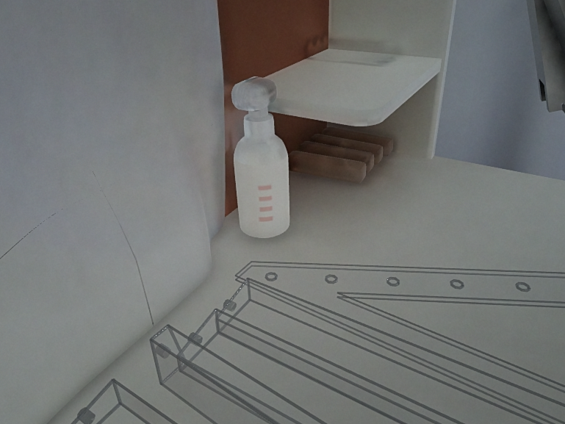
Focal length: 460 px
If you measured straight from the white shelf seen at <359, 95> to point <12, 98> with a ruler, what would you get?
=> It's about 22.4cm.
So how far away from us is the brown rectangular block seen at <337, 169> in this picture?
=> Roughly 42.8cm.
What's the depth of point <248, 189> in this frame?
=> Around 33.3cm.
Is the white bottle seen at <270, 194> more than 62cm from where the picture was taken? (yes/no)
=> no
